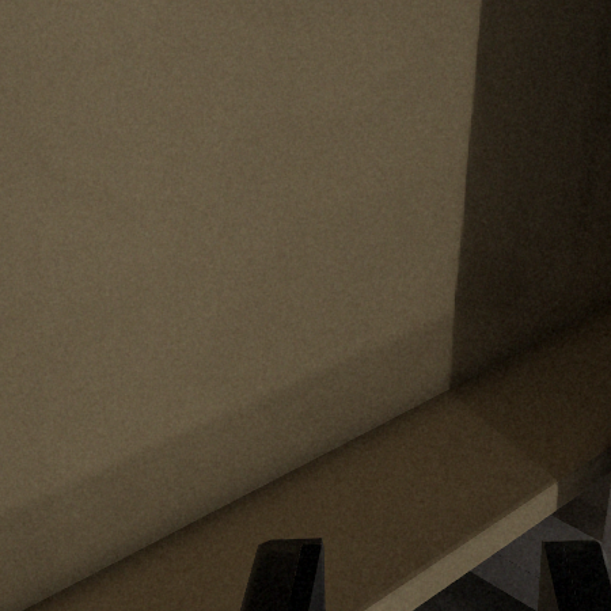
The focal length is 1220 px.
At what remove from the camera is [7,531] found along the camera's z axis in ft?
1.228

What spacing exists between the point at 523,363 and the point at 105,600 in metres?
0.228

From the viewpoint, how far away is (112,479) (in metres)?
0.397

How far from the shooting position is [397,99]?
17.01 inches

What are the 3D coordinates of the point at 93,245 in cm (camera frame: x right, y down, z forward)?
(-6.1, -1.8, 35.9)

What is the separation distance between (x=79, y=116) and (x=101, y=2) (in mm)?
32

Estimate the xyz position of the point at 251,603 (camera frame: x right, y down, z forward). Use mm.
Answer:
(-6, 33, 138)

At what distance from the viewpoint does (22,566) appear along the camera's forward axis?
15.09 inches

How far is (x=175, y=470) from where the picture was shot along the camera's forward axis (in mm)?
417

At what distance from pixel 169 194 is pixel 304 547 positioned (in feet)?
0.784

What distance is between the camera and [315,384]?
454 millimetres

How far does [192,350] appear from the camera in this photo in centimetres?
40.3

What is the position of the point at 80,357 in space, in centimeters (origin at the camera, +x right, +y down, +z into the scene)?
(-6.7, 1.5, 37.1)

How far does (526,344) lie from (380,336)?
10.8 centimetres

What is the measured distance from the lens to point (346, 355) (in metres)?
0.462

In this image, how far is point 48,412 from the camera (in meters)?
0.369
